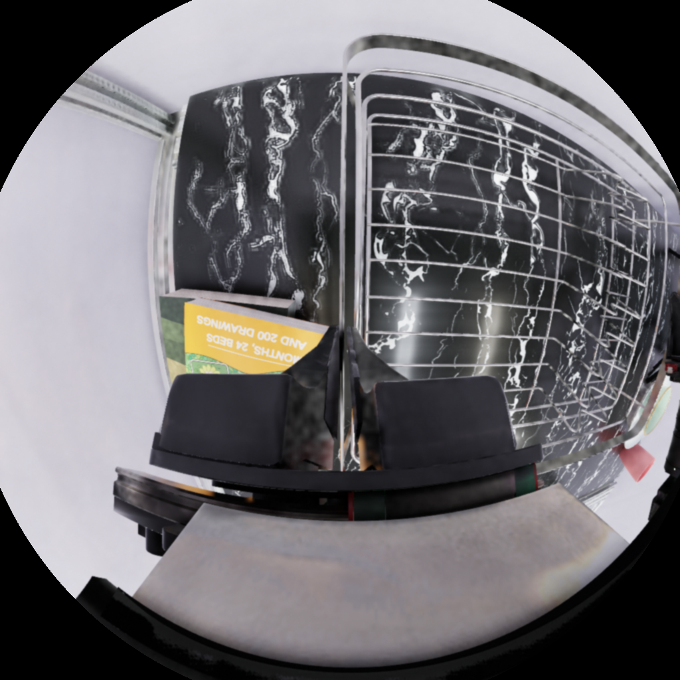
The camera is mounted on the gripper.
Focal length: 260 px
Looking at the spot at (117, 281) and the silver wire dish rack located at (360, 152), what sits nearer the lens is the silver wire dish rack located at (360, 152).
Going straight from the silver wire dish rack located at (360, 152) to the spot at (117, 281) covers 28 centimeters.
Between the spot at (519, 137) and the spot at (322, 151), the distance is 21 centimeters.
The direct distance between the spot at (287, 357) and the spot at (368, 59) works out to 30 centimeters.
Between the spot at (342, 117) and the spot at (519, 137), the lens is nearest to the spot at (342, 117).
In camera coordinates, the spot at (233, 204) has a depth of 20 centimeters.
From the lens, the spot at (368, 59) is about 14 centimeters away.
Taking depth into account, the spot at (342, 117) and the spot at (233, 204) are 16 centimeters apart.
